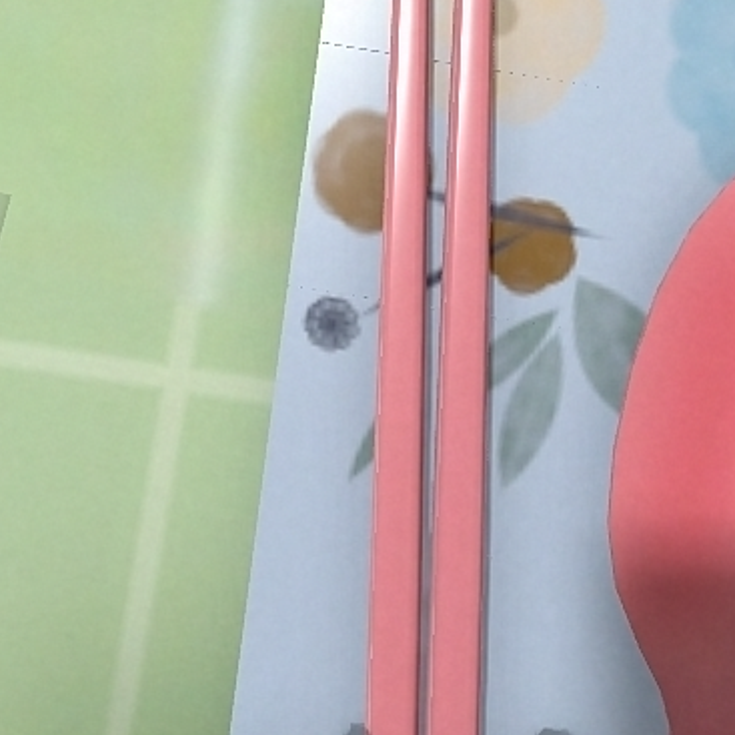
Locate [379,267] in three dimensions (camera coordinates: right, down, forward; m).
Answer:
(0.001, -0.010, 0.120)

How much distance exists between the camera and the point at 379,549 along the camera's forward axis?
118 mm

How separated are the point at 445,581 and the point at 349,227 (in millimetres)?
37

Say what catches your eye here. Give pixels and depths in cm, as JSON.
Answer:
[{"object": "pink chopstick", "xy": [459, 325], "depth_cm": 11.6}]

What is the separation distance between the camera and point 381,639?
0.391 ft

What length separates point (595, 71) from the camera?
11.6 cm

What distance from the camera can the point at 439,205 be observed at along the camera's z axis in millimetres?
119

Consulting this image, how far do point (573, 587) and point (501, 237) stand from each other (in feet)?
0.121

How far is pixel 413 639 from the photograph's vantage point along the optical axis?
0.391ft

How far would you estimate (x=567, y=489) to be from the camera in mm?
121

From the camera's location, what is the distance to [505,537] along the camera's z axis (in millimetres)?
122

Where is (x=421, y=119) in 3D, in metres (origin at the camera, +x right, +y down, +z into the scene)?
(0.005, -0.024, 0.115)

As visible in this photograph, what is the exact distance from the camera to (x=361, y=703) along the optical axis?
125 mm
